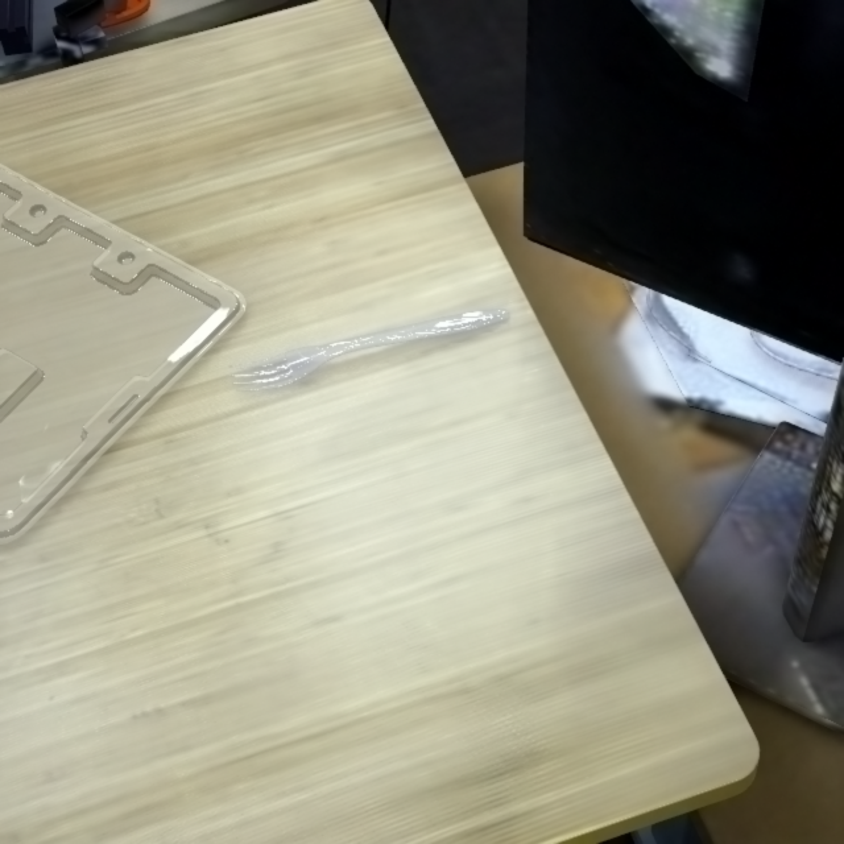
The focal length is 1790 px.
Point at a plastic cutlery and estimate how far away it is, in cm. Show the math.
Position in the image: (458, 325)
Opposite edges: (252, 377), (507, 313)
Apparent size = √((507 - 252)² + (377 - 313)²) = 263 px
True size ≈ 16.5 cm
Depth = focal length · true size / apparent size = 1790 · 16.5 / 263 = 112.3 cm
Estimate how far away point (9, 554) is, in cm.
104.0
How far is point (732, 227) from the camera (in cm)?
101.8
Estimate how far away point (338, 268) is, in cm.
116.3
